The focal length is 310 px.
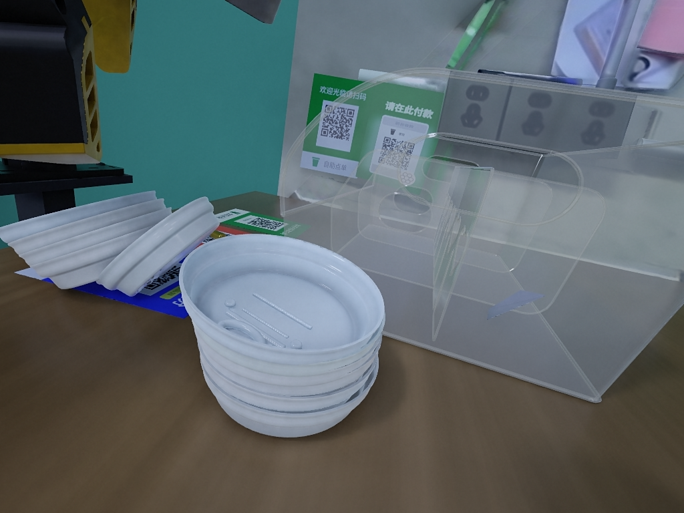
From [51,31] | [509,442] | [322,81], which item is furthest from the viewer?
[322,81]

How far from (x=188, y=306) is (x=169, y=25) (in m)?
1.744

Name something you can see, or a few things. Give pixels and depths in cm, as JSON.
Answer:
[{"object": "white lid", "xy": [148, 208], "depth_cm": 18.7}]

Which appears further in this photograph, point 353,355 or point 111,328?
point 111,328

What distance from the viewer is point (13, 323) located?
0.500 ft

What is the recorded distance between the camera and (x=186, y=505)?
9.4cm

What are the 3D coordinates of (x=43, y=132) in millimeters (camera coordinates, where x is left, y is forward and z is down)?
(101, 103, -42)

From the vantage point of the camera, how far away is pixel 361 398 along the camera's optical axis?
5.00 inches

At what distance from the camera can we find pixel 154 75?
1405mm

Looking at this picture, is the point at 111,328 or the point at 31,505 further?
the point at 111,328

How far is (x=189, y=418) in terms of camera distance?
0.399 feet

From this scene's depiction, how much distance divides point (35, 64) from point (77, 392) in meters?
0.117

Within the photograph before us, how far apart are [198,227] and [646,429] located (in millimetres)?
273

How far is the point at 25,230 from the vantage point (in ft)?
0.512

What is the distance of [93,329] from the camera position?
15.9 centimetres

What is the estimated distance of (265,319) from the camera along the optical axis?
0.416 feet

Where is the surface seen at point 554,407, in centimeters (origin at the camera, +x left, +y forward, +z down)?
(-11.6, 16.7, 8.3)

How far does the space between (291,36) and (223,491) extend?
5.036 feet
